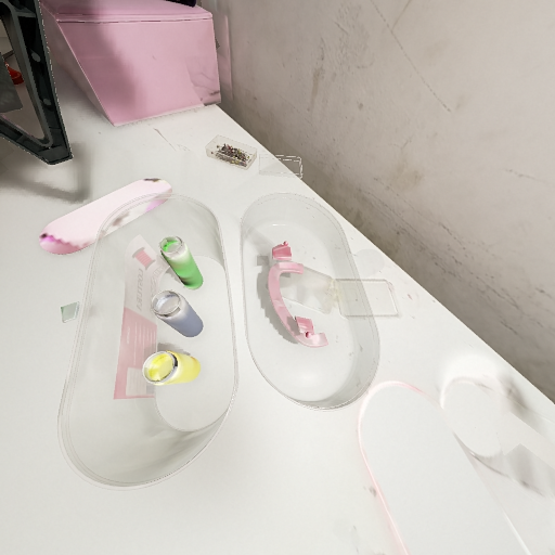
the clear square container lid at x=273, y=165 vs point x=302, y=328 farther: the clear square container lid at x=273, y=165
line length the clear square container lid at x=273, y=165 to point x=139, y=60: 204 mm
est. distance point x=112, y=98 to point x=302, y=328: 368 mm
point x=139, y=60 camera depth: 244 mm
est. distance point x=115, y=100 to point x=154, y=54: 76 mm
